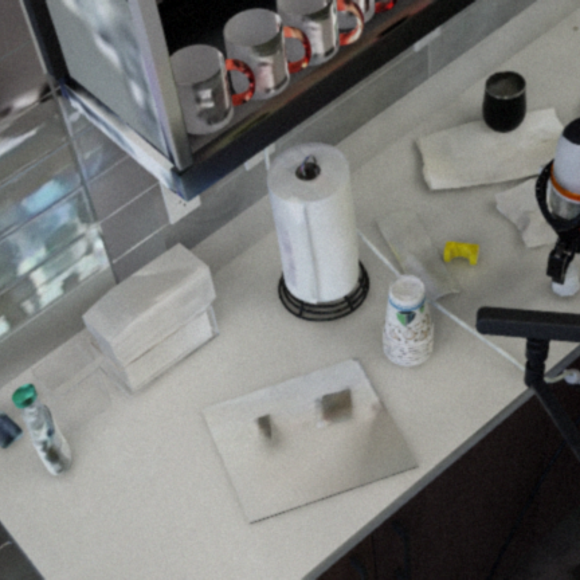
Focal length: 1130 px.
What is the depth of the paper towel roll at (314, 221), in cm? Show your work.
Real span ≈ 13.9 cm
Edge pixels: (275, 228), (354, 216)
Apparent span = √((354 − 275)² + (228 − 216)²) = 80 px
Distance from the camera = focal length × real span ÷ apparent span = 1130 × 13.9 ÷ 80 = 196.3 cm
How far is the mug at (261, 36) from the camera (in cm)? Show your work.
Real span ≈ 11.6 cm
Edge pixels: (246, 10), (288, 83)
Apparent span = √((288 − 246)² + (83 − 10)²) = 84 px
Distance from the camera = focal length × real span ÷ apparent span = 1130 × 11.6 ÷ 84 = 156.0 cm
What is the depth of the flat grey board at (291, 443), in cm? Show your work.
Real span ≈ 30.1 cm
Edge pixels: (225, 466), (387, 411)
Apparent span = √((387 − 225)² + (466 − 411)²) = 171 px
Distance from the camera = focal length × real span ÷ apparent span = 1130 × 30.1 ÷ 171 = 198.9 cm
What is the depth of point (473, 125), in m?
2.360
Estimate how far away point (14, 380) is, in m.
2.079
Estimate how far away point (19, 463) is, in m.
2.075
